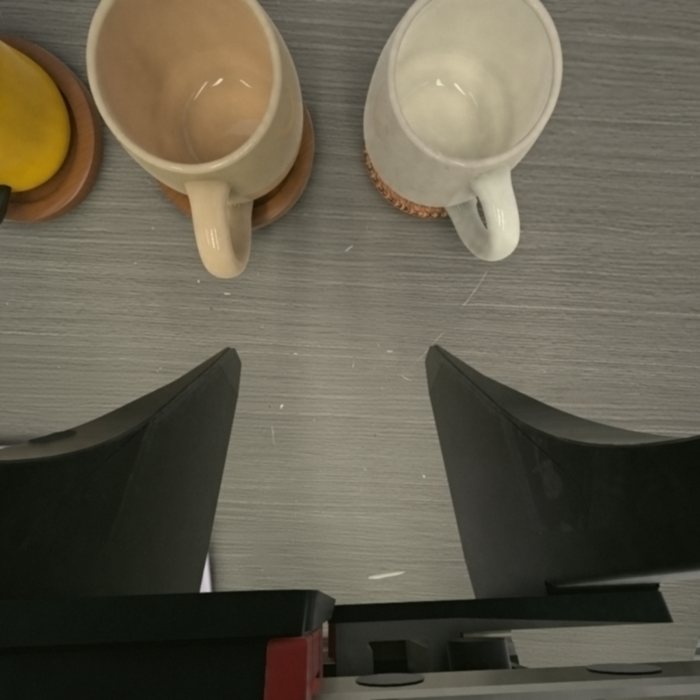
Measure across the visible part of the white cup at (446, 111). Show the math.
Physical size ≈ 8.4 cm
Edges: (368, 90), (537, 137)
Size in pixels = √((537 − 368)² + (137 − 90)²) = 175 px
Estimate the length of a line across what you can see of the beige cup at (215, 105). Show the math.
Physical size ≈ 8.6 cm
Edges: (136, 161), (290, 54)
Size in pixels = √((290 − 136)² + (161 − 54)²) = 188 px
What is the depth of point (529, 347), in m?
0.30
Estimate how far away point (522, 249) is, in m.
0.28
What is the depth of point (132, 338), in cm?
29.1
